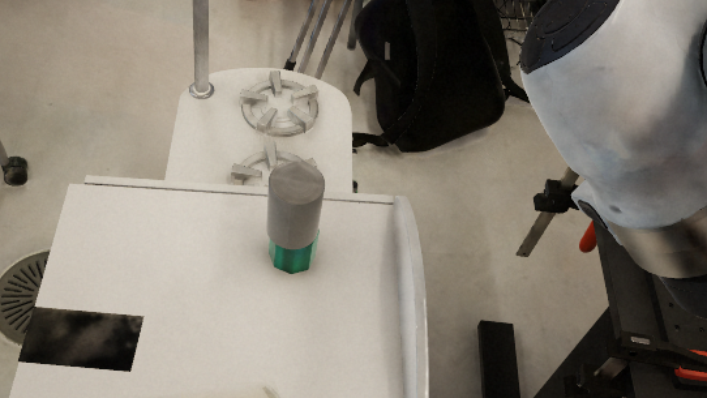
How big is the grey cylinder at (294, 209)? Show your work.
Actual size ≈ 7.3 cm
Opposite edges: (293, 248), (297, 160)
Size in the image = √((297 - 293)² + (248 - 160)²) = 88 px
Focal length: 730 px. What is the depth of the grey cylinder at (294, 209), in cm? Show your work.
Depth = focal length × actual size / size in the image = 730 × 7.3 / 88 = 60.6 cm
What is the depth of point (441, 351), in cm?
151.1
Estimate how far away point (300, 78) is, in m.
1.324
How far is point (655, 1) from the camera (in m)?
0.369
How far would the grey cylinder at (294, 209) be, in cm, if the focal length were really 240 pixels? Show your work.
Depth = focal length × actual size / size in the image = 240 × 7.3 / 88 = 19.9 cm
